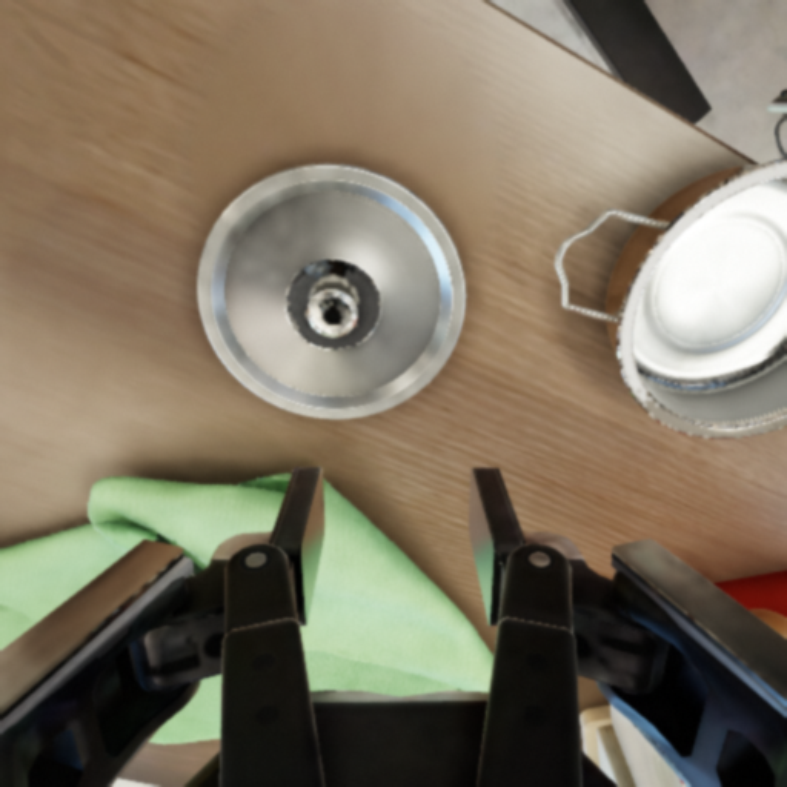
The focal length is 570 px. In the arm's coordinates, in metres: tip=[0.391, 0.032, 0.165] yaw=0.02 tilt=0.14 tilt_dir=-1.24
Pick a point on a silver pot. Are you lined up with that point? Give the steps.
Silver pot: at (672, 285)
Spot straight below the gripper: (387, 367)
Offset right in the image ≈ 0.108 m
Offset up in the image ≈ 0.032 m
Image right, in the arm's axes = (cos(yaw), sin(yaw)) = (cos(0.02), sin(0.02)) = (1.000, 0.020)
Image up, in the arm's axes = (-sin(yaw), cos(yaw)) = (-0.020, 1.000)
Move = offset right * image right + offset up * image up = 0.108 * (1.000, 0.020) + 0.032 * (-0.020, 1.000) = (0.107, 0.034) m
Target = tip + move = (0.391, 0.032) + (0.107, 0.034) = (0.498, 0.066) m
Distance to move = sqrt(0.107^2 + 0.034^2) = 0.112 m
Lined up (within 0.02 m)? 0.112 >= 0.02, so no
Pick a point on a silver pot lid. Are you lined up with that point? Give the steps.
Silver pot lid: at (360, 275)
Spot straight below the gripper: (387, 367)
Offset right in the image ≈ -0.010 m
Offset up in the image ≈ 0.038 m
Image right, in the arm's axes = (cos(yaw), sin(yaw)) = (cos(0.02), sin(0.02)) = (1.000, 0.020)
Image up, in the arm's axes = (-sin(yaw), cos(yaw)) = (-0.020, 1.000)
Move = offset right * image right + offset up * image up = -0.010 * (1.000, 0.020) + 0.038 * (-0.020, 1.000) = (-0.011, 0.038) m
Target = tip + move = (0.391, 0.032) + (-0.011, 0.038) = (0.380, 0.070) m
Distance to move = sqrt((-0.011)^2 + 0.038^2) = 0.040 m
Lined up (within 0.02 m)? 0.040 >= 0.02, so no
